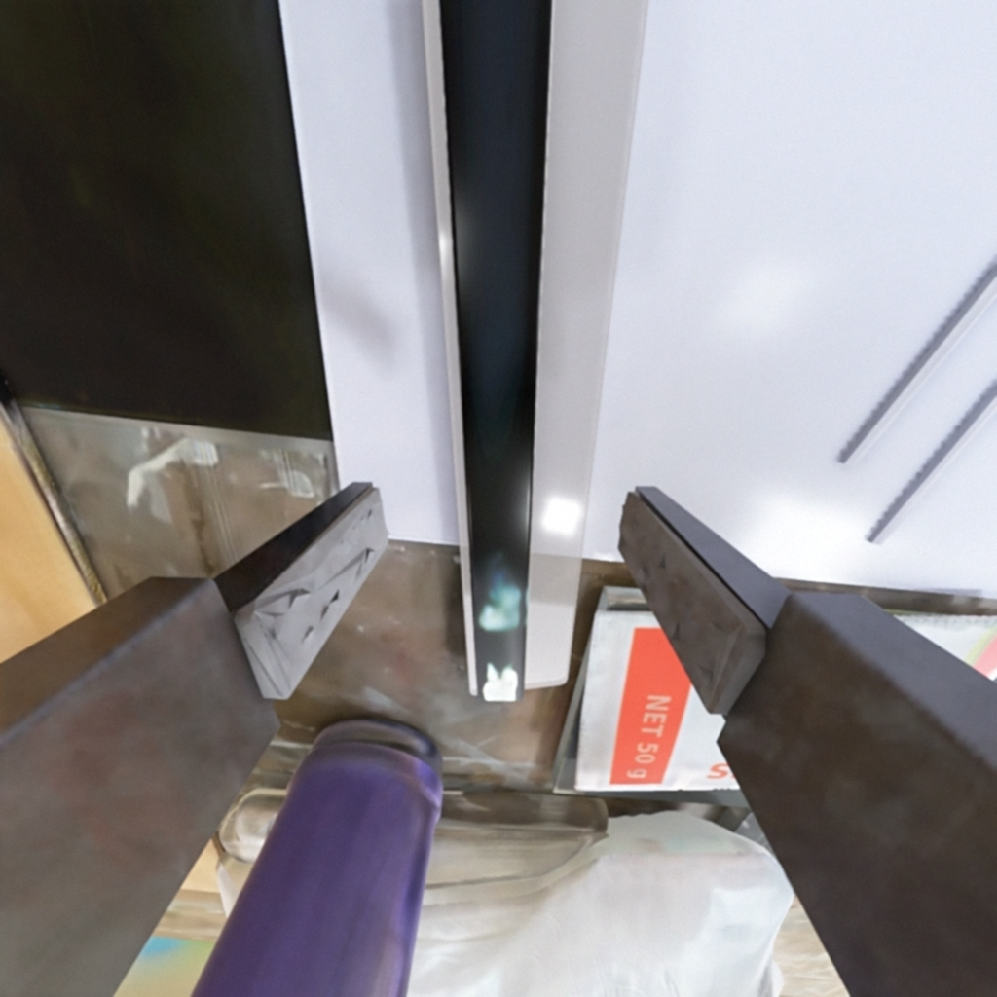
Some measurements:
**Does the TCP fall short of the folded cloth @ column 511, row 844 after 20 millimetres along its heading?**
yes

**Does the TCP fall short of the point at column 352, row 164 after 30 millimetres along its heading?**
yes

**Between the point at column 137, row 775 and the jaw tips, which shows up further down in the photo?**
the point at column 137, row 775

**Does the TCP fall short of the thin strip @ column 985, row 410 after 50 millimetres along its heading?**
yes

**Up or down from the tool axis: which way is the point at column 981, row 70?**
up

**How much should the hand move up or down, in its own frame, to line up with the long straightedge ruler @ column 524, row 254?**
up by 60 millimetres

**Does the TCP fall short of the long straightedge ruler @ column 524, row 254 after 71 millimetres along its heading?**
no

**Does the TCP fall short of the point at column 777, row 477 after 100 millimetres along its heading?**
no

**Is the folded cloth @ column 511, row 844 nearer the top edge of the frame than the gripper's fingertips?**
no

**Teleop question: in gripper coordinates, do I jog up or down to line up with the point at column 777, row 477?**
down

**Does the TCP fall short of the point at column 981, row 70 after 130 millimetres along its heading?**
no

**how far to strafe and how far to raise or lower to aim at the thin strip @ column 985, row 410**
right by 177 millimetres, up by 15 millimetres

